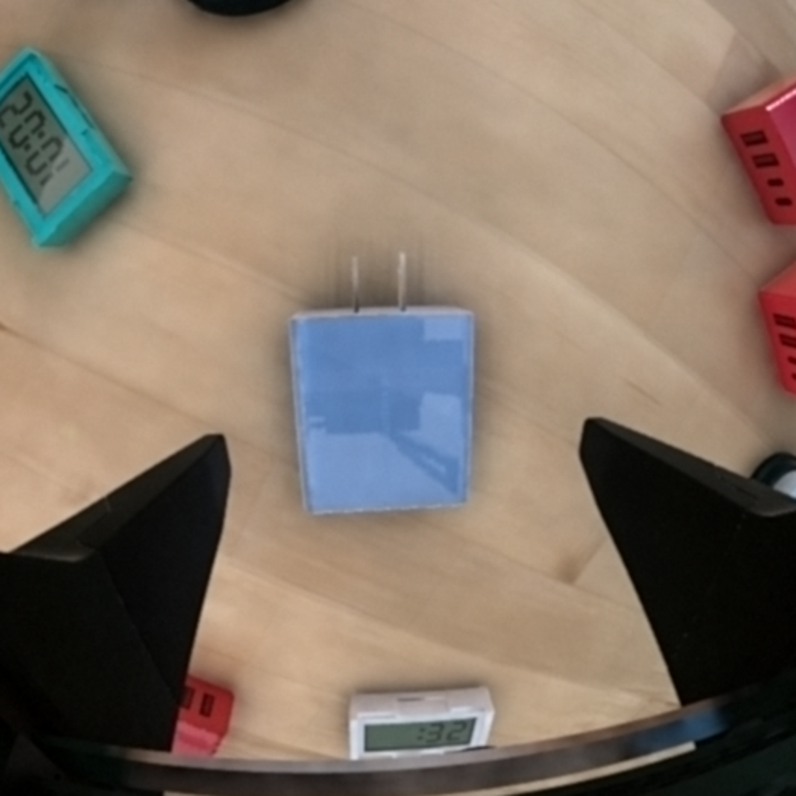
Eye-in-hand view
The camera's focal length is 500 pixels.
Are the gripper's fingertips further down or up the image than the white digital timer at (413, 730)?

In the image, the gripper's fingertips appear further up.

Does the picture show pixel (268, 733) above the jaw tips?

No.

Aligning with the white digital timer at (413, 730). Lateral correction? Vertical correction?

Aiming the tool tip at the white digital timer at (413, 730) without moving forward requires 0.4 inches to the right and 5.9 inches down.

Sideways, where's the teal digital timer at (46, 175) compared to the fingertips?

The off-center distance of the teal digital timer at (46, 175) from the gripper centerline is 4.1 inches to the left.

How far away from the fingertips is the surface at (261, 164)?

Right now, the surface at (261, 164) is 3.8 inches from the gripper tips.

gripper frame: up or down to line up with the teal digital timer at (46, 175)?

To aim directly at the teal digital timer at (46, 175), the end effector must shift, in its own frame, up.

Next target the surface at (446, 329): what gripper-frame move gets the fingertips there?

Using the gripper's own axes, the move from the fingertips to the surface at (446, 329) is 0.5 inches to the right, 0.8 inches up and 1.1 inches forward.

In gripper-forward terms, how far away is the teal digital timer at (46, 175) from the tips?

The fingertips would draw even with the teal digital timer at (46, 175) after a forward move of 1.9 inches.

